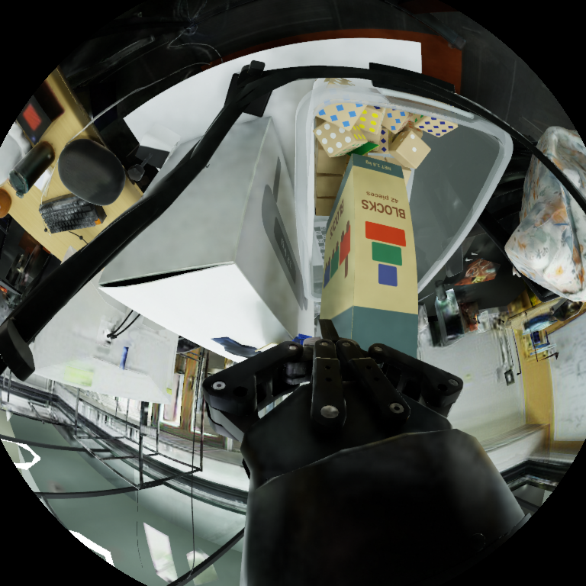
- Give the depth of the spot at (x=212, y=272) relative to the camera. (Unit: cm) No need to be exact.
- about 21 cm
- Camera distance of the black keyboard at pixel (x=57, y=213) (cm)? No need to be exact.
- about 40 cm
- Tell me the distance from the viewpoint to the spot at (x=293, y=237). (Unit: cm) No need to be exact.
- about 51 cm
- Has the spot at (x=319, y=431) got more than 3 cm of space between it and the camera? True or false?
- true
